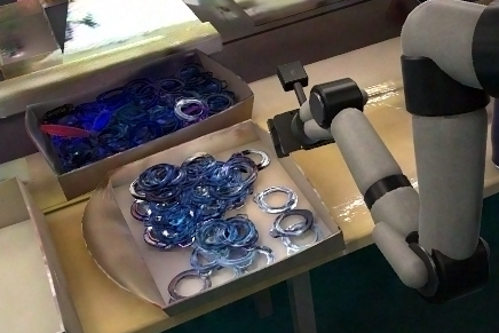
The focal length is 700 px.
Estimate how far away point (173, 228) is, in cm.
122.3
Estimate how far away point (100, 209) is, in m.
1.282
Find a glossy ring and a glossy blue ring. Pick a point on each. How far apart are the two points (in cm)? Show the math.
Glossy ring: at (307, 227), depth ≈ 120.4 cm
Glossy blue ring: at (195, 209), depth ≈ 125.2 cm
Difference in the image plane ≈ 20.1 cm
Depth difference = 125.2 − 120.4 = 4.8 cm
Total distance = √(difference in the image plane² + depth difference²) = √(20.1² + 4.8²) = 20.7 cm
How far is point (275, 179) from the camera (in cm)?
133.6
